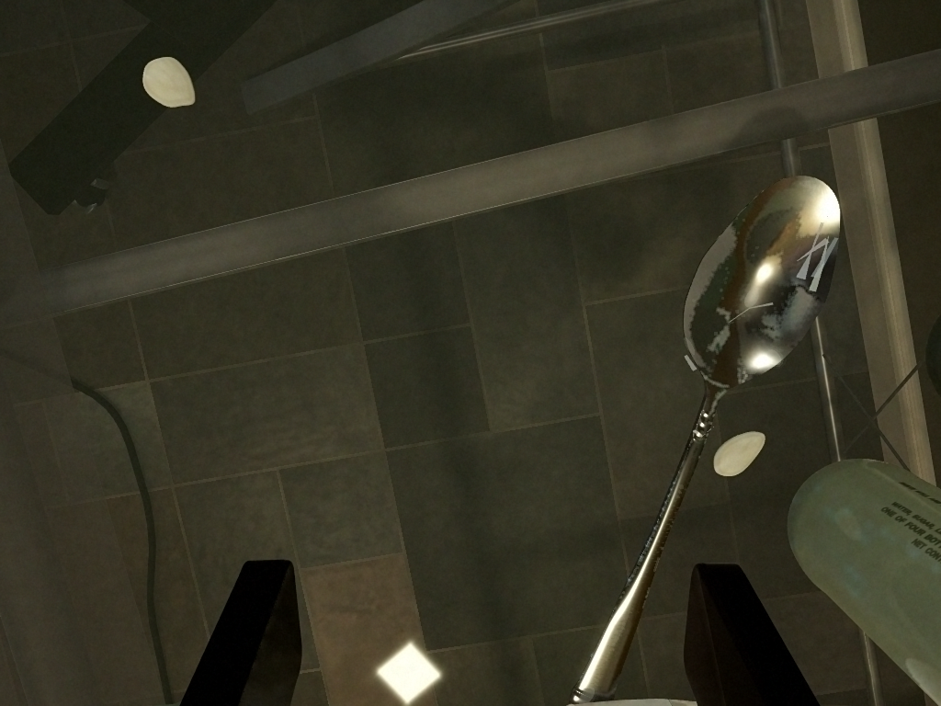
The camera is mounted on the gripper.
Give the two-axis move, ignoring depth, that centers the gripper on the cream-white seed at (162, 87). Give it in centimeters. left 10.4 cm / up 7.3 cm
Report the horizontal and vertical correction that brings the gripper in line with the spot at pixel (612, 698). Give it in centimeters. right 4.8 cm / down 13.4 cm
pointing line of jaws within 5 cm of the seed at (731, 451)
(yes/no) no
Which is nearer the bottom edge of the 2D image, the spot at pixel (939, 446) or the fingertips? the fingertips
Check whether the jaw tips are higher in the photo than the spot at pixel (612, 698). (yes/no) yes
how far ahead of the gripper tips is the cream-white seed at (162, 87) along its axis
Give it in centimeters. 15.5 cm
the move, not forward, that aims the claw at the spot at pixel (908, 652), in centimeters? right 10.5 cm / down 5.4 cm
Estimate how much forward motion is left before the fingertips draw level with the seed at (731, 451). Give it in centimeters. 12.2 cm
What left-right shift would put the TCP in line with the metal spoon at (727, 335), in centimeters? right 8.4 cm
